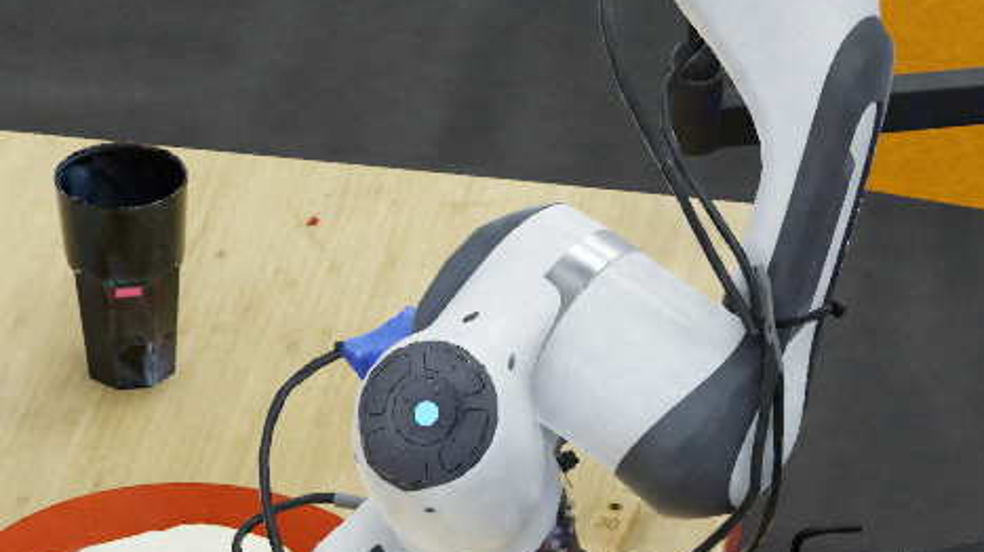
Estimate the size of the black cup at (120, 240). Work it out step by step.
Actual size ≈ 14.5 cm
Edge pixels: (120, 141), (120, 389)
Apparent size = 389 - 141 = 248 px
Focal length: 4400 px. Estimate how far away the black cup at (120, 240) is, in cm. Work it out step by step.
Depth = focal length * actual size / apparent size = 4400 * 14.5 / 248 = 257.3 cm
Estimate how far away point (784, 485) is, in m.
4.014
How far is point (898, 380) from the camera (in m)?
4.160
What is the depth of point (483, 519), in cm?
208.0
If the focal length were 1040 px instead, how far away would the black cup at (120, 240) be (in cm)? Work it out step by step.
Depth = focal length * actual size / apparent size = 1040 * 14.5 / 248 = 60.8 cm
